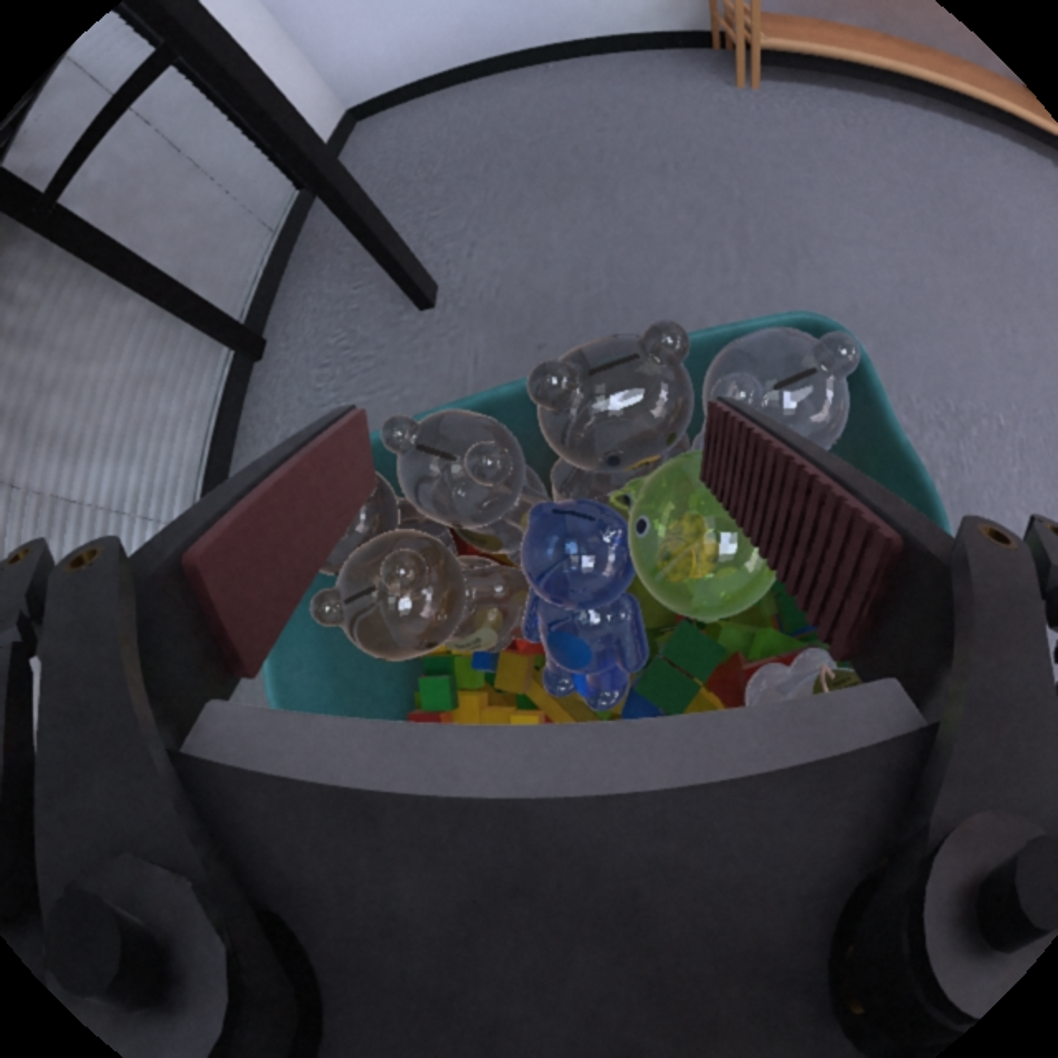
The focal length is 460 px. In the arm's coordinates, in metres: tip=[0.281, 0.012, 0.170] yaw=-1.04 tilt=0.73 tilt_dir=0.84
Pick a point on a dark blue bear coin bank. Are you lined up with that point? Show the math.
Dark blue bear coin bank: pixel (597, 559)
Going straight down, the gripper lands at: (599, 515)
Offset right in the image ≈ -0.002 m
Offset up in the image ≈ -0.025 m
Image right, in the arm's axes = (cos(yaw), sin(yaw)) = (cos(-1.04), sin(-1.04)) = (0.506, -0.862)
Image up, in the arm's axes = (-sin(yaw), cos(yaw)) = (0.862, 0.506)
Move = offset right × image right + offset up × image up = -0.002 × (0.506, -0.862) + (-0.025) × (0.862, 0.506) = (-0.023, -0.011) m
New position = tip + move = (0.281, 0.012) + (-0.023, -0.011) = (0.258, 0.001) m
Length of the move = √((-0.023)² + (-0.011)²) = 0.025 m
Lined up (within 0.02 m)? 0.025 ≥ 0.02, so no
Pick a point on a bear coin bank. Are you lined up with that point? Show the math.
Bear coin bank: pixel (415, 600)
Going straight down, the gripper lands at: (599, 515)
Offset right in the image ≈ -0.090 m
Offset up in the image ≈ -0.043 m
Image right, in the arm's axes = (cos(yaw), sin(yaw)) = (cos(-1.04), sin(-1.04)) = (0.506, -0.862)
Image up, in the arm's axes = (-sin(yaw), cos(yaw)) = (0.862, 0.506)
Move = offset right × image right + offset up × image up = -0.090 × (0.506, -0.862) + (-0.043) × (0.862, 0.506) = (-0.083, 0.056) m
New position = tip + move = (0.281, 0.012) + (-0.083, 0.056) = (0.198, 0.068) m
Length of the move = √((-0.083)² + 0.056²) = 0.100 m
Lined up (within 0.02 m)? 0.100 ≥ 0.02, so no
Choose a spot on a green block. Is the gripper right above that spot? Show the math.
Green block: pixel (440, 690)
Going straight down, the gripper lands at: (599, 515)
Offset right in the image ≈ -0.158 m
Offset up in the image ≈ -0.117 m
Image right, in the arm's axes = (cos(yaw), sin(yaw)) = (cos(-1.04), sin(-1.04)) = (0.506, -0.862)
Image up, in the arm's axes = (-sin(yaw), cos(yaw)) = (0.862, 0.506)
Move = offset right × image right + offset up × image up = -0.158 × (0.506, -0.862) + (-0.117) × (0.862, 0.506) = (-0.181, 0.077) m
New position = tip + move = (0.281, 0.012) + (-0.181, 0.077) = (0.100, 0.089) m
Length of the move = √((-0.181)² + 0.077²) = 0.197 m
Lined up (within 0.02 m)? 0.197 ≥ 0.02, so no
